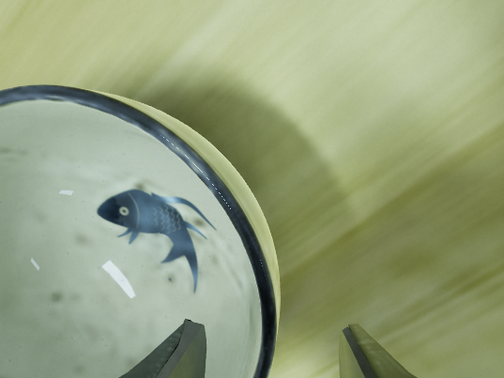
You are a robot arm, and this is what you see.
distance gripper fingertips→pixel (269, 152)?
6.9 cm

Do we move right or left to line up with pixel (404, 69)?
right

Give the along-axis distance from the fingertip plane to pixel (404, 69).
7.0 cm

